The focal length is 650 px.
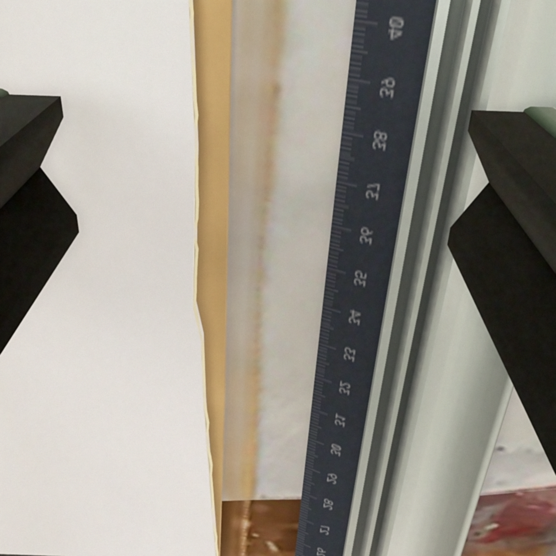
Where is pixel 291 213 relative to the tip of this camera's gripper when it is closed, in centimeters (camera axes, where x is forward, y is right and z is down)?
(2.8, 0.5, 0.5)

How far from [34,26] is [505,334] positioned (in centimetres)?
8.8

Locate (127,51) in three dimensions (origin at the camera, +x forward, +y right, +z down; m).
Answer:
(0.108, -0.025, -0.038)

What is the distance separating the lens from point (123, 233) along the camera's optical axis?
0.410 ft

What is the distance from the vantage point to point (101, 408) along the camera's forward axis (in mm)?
148

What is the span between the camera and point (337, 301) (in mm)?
138

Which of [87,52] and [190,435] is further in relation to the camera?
[190,435]

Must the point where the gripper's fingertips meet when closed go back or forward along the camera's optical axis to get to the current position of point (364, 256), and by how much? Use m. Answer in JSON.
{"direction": "forward", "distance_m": 0.029}

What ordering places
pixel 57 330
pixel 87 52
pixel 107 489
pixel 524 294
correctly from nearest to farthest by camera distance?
pixel 524 294 → pixel 87 52 → pixel 57 330 → pixel 107 489

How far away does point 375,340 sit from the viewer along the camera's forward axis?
138 mm

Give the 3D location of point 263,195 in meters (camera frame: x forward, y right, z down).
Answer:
(0.128, -0.003, -0.016)

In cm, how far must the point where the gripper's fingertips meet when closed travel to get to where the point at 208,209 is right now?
2.9

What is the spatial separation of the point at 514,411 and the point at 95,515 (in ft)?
0.35

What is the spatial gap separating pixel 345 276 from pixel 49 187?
0.06 m

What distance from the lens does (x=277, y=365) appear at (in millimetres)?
149

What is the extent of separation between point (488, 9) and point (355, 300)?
60 mm

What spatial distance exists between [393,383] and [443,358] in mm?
13

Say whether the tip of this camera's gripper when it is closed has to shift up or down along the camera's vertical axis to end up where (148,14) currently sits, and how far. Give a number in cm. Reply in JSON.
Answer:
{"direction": "up", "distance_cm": 2.4}

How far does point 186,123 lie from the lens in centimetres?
11.3

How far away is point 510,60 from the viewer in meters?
0.11

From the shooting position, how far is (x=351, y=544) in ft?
0.56

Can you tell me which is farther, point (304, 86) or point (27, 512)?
point (27, 512)

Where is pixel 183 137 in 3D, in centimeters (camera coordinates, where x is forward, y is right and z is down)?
(11.5, -1.7, -2.5)

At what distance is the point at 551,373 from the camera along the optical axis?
0.07 m

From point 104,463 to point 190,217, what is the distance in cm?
7.1

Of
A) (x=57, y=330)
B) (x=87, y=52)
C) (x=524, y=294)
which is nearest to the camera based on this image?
(x=524, y=294)

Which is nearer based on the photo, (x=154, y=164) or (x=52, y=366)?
(x=154, y=164)
